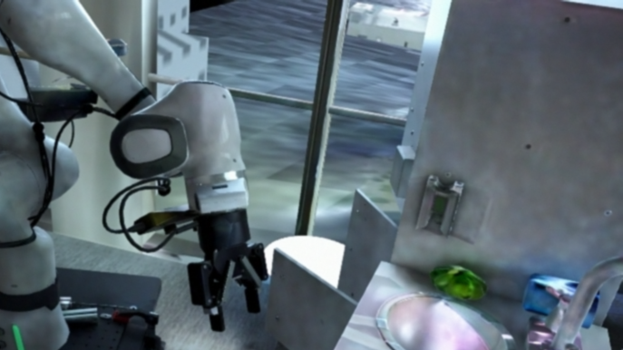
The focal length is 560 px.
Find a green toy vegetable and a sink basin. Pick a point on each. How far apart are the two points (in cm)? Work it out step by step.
Green toy vegetable: pixel (453, 275), depth ~ 74.5 cm
Sink basin: pixel (463, 329), depth ~ 74.1 cm
Gap in the image plane ~ 7.2 cm
Depth gap = 74.5 - 74.1 = 0.4 cm
Total distance = sqrt(gap in the image plane**2 + depth gap**2) = sqrt(7.2**2 + 0.4**2) = 7.2 cm
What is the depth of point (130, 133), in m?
0.753
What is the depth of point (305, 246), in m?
2.507
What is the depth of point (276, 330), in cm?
106.6
